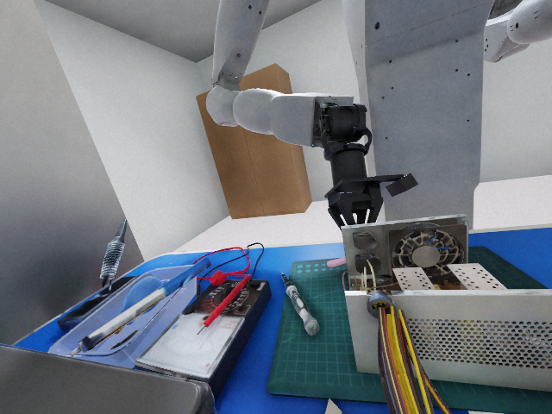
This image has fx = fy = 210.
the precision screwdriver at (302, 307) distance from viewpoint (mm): 261
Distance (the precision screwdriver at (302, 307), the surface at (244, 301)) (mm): 76
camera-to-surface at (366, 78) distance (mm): 411
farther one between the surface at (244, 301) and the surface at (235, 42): surface at (235, 42)
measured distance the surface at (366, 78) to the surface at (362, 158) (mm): 186
